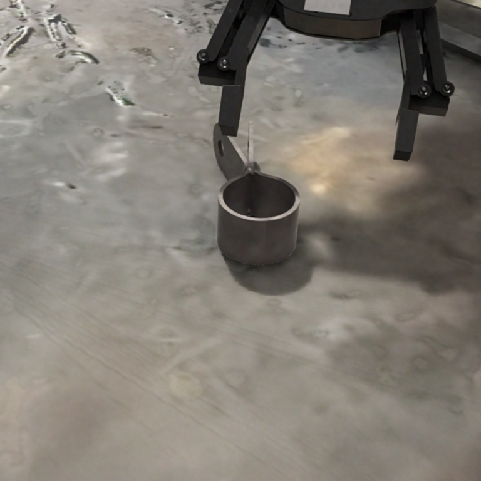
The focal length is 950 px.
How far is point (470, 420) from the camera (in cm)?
35.9
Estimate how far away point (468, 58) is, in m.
0.60
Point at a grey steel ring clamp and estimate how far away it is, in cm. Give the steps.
Pixel: (268, 208)
Edge pixels: (218, 195), (298, 192)
Size in pixels = sqrt((298 - 218)^2 + (195 - 192)^2) = 80 px
Actual size ≈ 3.6 cm
Distance from the camera = focal length * actual size / size in pixels = 950 * 3.6 / 80 = 42.8 cm
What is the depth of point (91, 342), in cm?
38.5
